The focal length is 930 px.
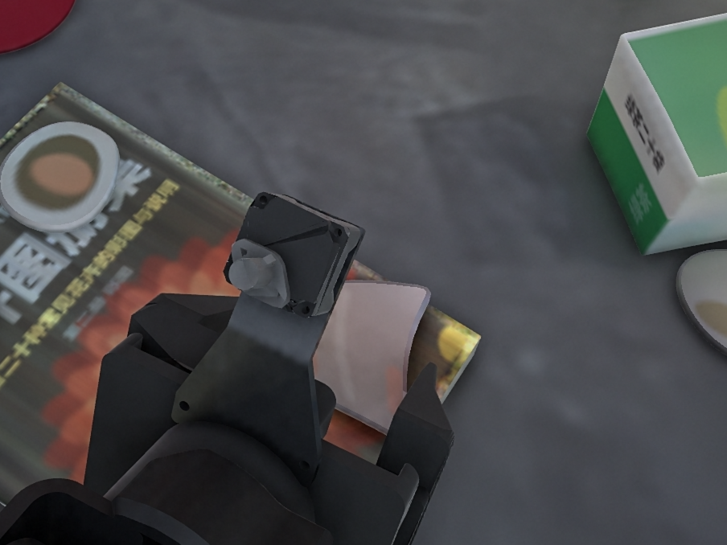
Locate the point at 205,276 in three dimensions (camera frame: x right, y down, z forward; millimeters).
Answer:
(-68, 2, 402)

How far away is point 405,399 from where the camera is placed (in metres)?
0.302

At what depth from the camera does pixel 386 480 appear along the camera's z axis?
0.265 m

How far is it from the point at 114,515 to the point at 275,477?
49 millimetres

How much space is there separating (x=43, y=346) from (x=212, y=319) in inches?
4.38

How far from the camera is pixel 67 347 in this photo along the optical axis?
0.385 metres

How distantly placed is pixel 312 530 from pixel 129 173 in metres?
0.231

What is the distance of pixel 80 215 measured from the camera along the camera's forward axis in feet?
1.345

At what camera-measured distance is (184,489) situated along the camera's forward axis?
0.784ft

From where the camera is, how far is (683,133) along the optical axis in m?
0.375

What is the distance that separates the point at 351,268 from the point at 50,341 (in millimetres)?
129

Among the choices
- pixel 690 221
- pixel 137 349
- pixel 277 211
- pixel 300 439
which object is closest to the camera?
pixel 277 211

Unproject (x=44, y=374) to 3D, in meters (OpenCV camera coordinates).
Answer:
(-0.130, 0.042, 0.380)

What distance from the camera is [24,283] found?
398 mm

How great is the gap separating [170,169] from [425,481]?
0.674 ft

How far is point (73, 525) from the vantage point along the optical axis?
9.51 inches

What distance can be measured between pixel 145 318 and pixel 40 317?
114 millimetres

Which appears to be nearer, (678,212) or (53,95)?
(678,212)

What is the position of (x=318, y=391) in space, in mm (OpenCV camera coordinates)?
(-14, 37, 288)

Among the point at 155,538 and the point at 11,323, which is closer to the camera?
the point at 155,538

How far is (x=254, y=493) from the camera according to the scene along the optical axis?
248mm

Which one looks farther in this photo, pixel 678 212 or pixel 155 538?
pixel 678 212

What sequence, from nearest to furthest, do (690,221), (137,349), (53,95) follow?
(137,349), (690,221), (53,95)
